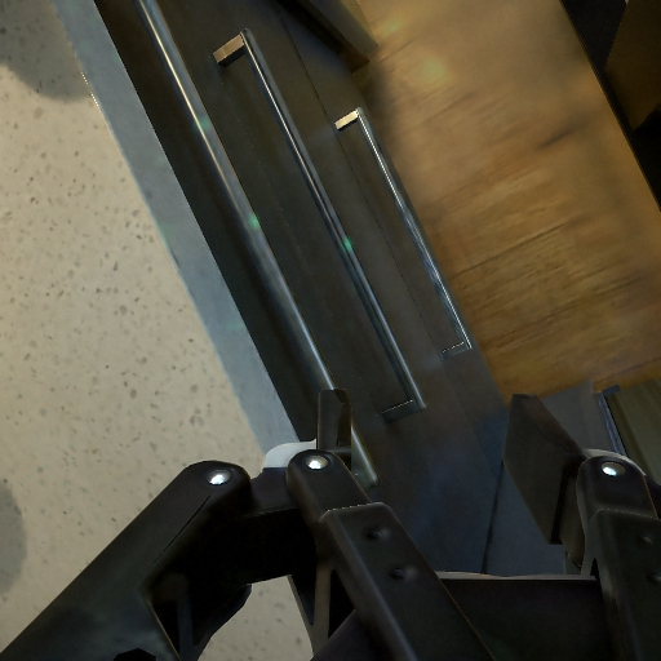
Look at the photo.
viewer distance to the spot at pixel column 541, row 9 - 1012 millimetres
viewer distance to the drawer at column 455, row 359 - 835 millimetres
viewer distance to the spot at pixel column 548, row 457 - 139 millimetres
viewer distance to the spot at pixel column 8, row 431 - 318 millimetres
viewer distance to the spot at pixel column 111, row 208 - 278 millimetres
viewer distance to the spot at pixel column 70, row 80 - 276 millimetres
